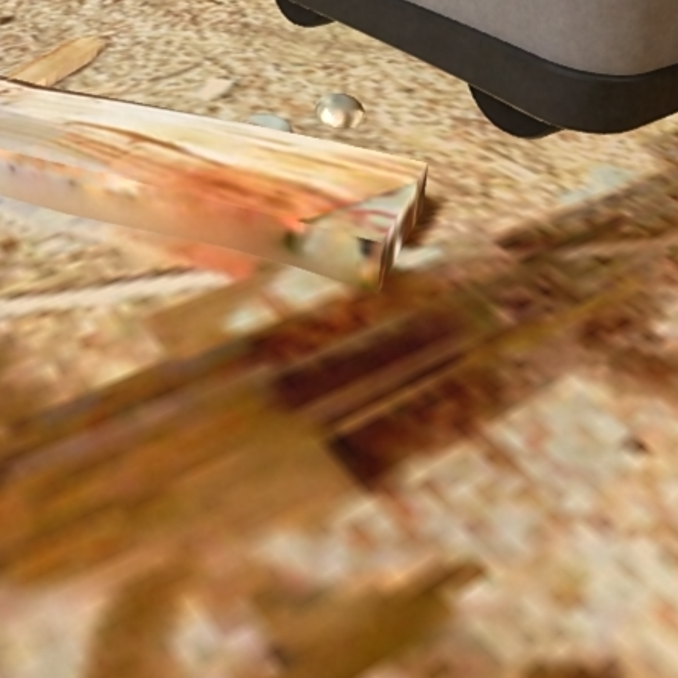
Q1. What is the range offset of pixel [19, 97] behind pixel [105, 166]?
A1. Approximately 11.1 centimeters.

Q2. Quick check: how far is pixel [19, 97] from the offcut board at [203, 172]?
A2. Approximately 25.1 centimeters.

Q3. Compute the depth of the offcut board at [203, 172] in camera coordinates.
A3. Approximately 50.2 centimeters.

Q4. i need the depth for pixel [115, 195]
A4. Approximately 50.7 centimeters.

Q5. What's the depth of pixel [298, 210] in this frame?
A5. Approximately 46.9 centimeters.

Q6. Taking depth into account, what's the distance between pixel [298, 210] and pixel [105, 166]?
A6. Approximately 15.1 centimeters.

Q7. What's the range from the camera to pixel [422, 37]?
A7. Approximately 65.3 centimeters.

